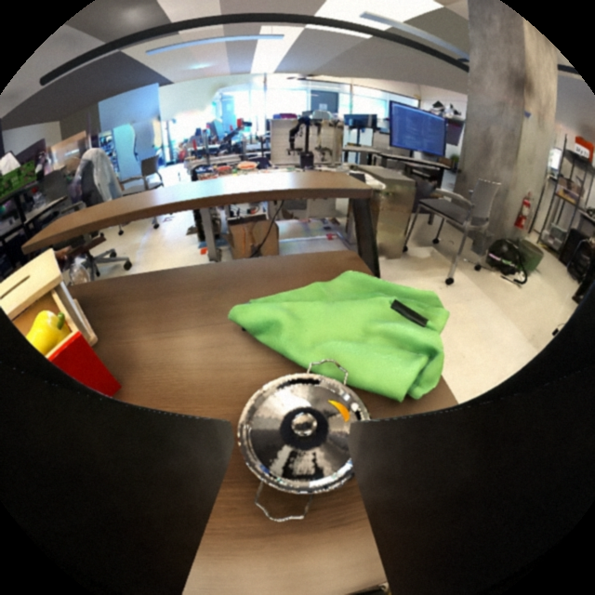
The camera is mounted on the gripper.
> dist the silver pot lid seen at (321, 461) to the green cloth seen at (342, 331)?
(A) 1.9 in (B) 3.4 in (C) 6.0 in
C
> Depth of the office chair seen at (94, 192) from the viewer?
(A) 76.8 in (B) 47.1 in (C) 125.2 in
B
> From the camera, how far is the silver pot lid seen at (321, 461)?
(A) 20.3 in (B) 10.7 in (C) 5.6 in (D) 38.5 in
C
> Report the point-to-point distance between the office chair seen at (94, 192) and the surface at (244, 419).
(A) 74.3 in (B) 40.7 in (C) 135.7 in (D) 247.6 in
A
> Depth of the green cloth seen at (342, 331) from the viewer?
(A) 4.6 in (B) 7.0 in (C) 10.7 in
C
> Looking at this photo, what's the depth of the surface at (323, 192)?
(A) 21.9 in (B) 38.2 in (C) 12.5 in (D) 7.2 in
C
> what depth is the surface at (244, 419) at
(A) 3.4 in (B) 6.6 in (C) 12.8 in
B
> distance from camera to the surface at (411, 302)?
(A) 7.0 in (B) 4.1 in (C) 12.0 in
C
